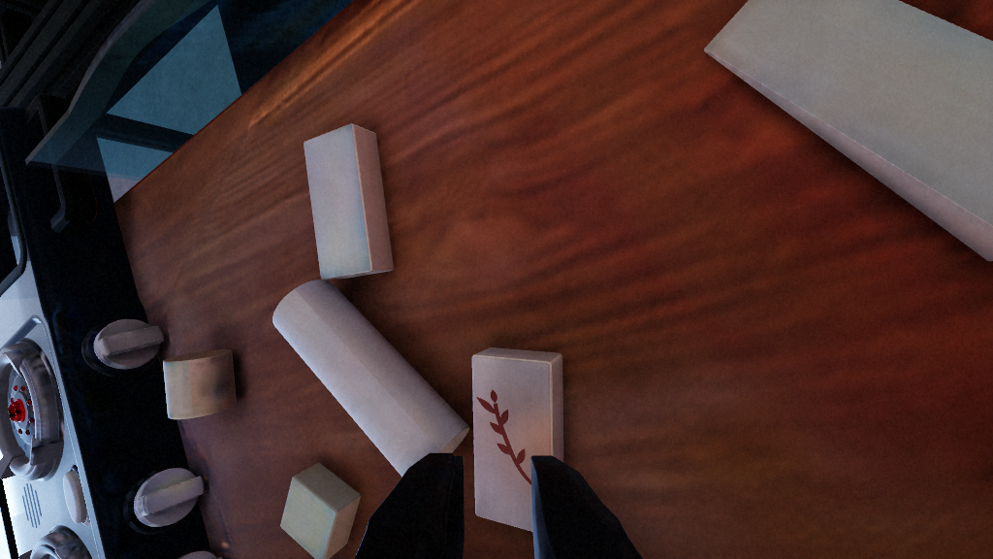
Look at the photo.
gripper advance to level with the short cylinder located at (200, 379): 9.1cm.
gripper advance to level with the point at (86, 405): 10.9cm.
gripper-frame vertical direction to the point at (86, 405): Down.
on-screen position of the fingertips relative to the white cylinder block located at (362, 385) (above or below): Below.
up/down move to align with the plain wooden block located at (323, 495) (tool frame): Down 3.8cm.
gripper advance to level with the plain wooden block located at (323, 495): 6.7cm.
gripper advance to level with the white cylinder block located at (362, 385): 3.7cm.
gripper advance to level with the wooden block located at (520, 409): 2.5cm.
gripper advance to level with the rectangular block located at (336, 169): 6.0cm.
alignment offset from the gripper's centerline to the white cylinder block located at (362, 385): Left 5.1cm, up 2.2cm.
